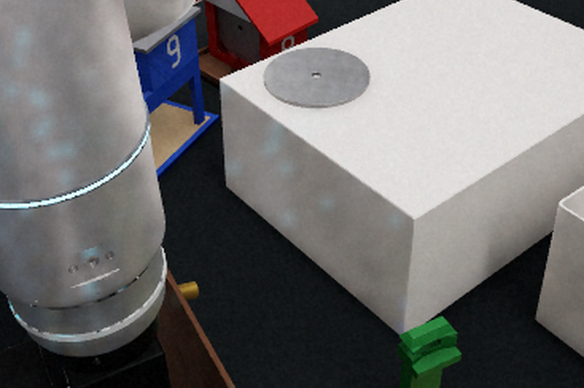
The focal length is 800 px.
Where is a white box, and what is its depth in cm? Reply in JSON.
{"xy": [517, 89], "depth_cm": 79.6}
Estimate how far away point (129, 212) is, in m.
0.39
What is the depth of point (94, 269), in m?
0.39
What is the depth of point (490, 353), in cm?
71.7
